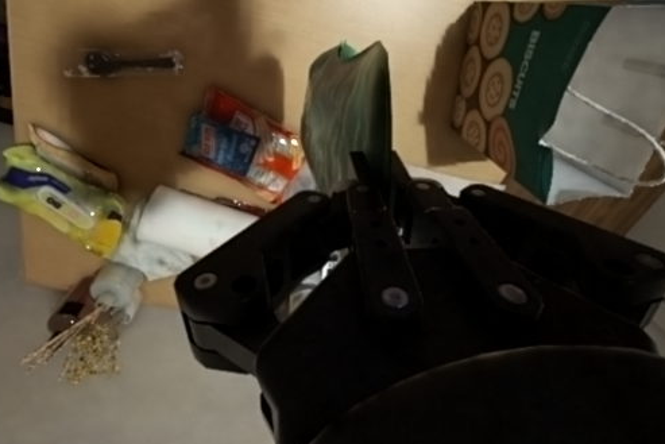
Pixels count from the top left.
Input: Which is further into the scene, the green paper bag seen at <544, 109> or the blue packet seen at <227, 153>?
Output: The blue packet
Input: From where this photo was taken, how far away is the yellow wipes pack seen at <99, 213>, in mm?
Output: 617 millimetres
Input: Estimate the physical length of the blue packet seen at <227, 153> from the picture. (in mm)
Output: 119 millimetres
